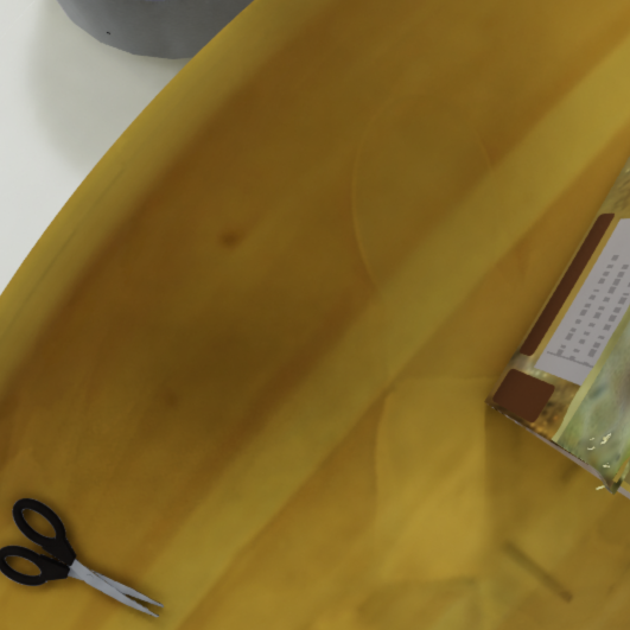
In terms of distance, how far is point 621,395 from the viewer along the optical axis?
0.22 meters

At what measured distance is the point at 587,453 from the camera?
21.9cm

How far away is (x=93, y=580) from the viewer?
35.8 cm

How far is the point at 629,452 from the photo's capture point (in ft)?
0.77

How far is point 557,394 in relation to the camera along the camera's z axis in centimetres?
31.6

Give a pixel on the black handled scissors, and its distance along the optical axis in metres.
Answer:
[108,586], 0.359 metres

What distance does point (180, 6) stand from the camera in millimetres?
768

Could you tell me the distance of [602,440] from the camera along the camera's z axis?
8.74 inches

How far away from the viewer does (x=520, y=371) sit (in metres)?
0.37
